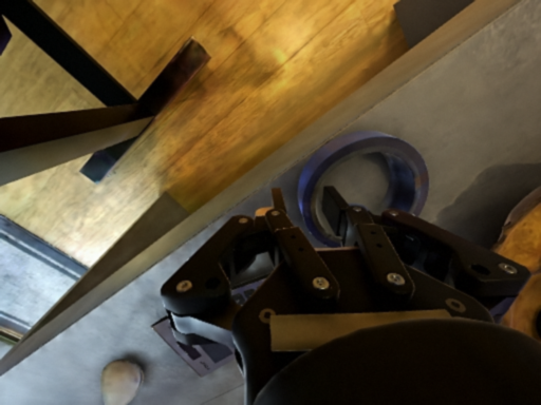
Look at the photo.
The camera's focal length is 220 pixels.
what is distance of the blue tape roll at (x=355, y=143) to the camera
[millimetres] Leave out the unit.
147
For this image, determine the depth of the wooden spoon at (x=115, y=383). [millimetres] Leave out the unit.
290
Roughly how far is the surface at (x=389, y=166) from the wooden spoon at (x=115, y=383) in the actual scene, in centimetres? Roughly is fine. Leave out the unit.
41
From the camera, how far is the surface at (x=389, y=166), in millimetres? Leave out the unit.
180
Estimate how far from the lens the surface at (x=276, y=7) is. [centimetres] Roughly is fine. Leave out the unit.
72
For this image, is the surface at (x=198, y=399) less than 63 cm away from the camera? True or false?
True
